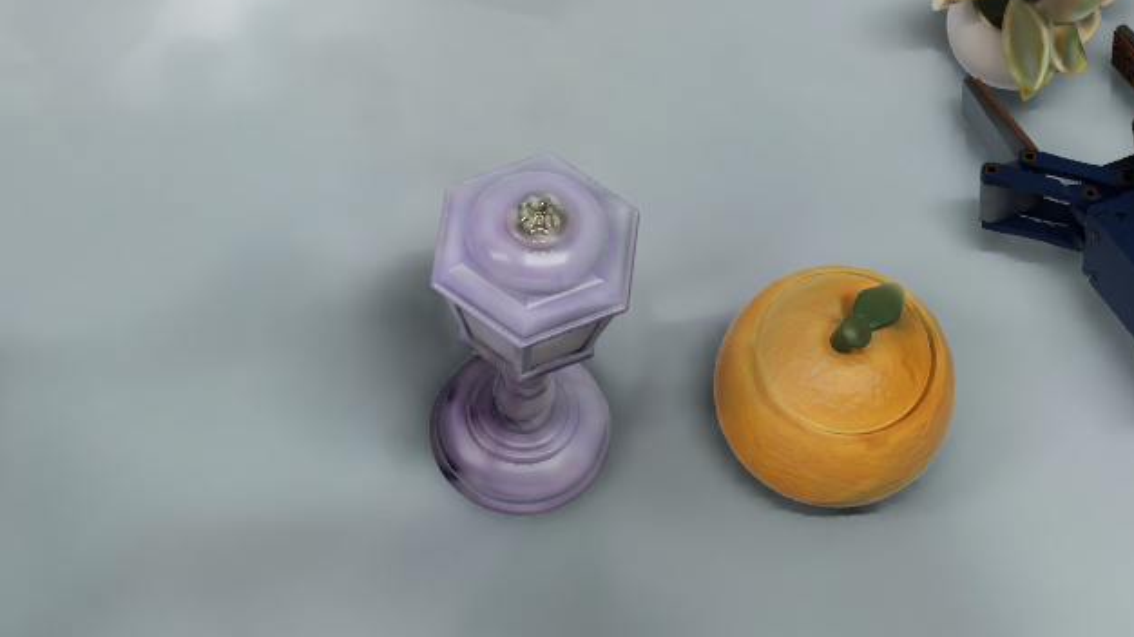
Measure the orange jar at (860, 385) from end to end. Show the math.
Physical span ≈ 9.9 cm
Edge pixels: (713, 385), (956, 385)
Apparent span = 956 - 713 = 243 px
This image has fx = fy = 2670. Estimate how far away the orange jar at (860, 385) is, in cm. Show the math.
Depth = focal length * physical span / apparent span = 2670 * 9.9 / 243 = 108.8 cm
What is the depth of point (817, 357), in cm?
106.7
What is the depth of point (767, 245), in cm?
117.6
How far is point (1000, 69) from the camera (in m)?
1.21
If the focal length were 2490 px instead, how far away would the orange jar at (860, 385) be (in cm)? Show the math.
Depth = focal length * physical span / apparent span = 2490 * 9.9 / 243 = 101.4 cm
